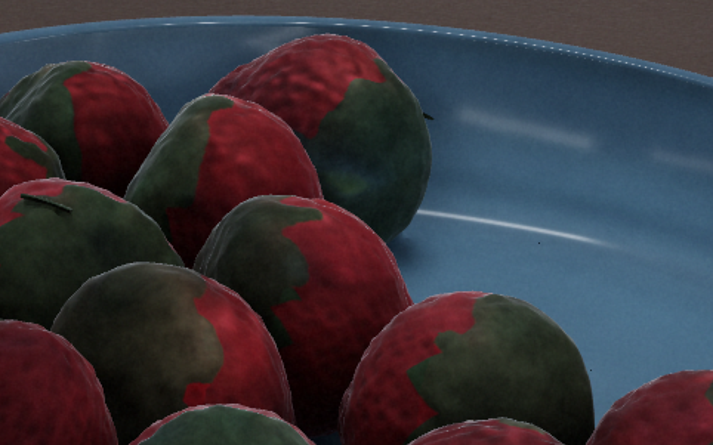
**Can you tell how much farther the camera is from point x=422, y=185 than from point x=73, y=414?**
I'd say 12.8 cm.

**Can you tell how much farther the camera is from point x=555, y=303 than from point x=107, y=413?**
I'd say 10.9 cm.

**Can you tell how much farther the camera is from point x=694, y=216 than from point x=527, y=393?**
I'd say 11.2 cm.

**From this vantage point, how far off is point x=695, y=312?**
Its depth is about 50.9 cm.

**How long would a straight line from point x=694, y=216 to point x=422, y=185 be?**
Straight line: 4.4 cm.

